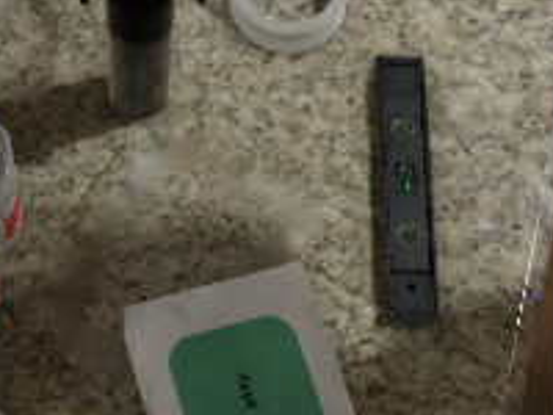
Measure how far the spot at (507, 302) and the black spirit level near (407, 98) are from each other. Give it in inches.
7.1
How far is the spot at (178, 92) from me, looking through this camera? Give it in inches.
46.7
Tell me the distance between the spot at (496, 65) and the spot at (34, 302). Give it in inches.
17.0
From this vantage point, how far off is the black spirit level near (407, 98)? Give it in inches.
46.6
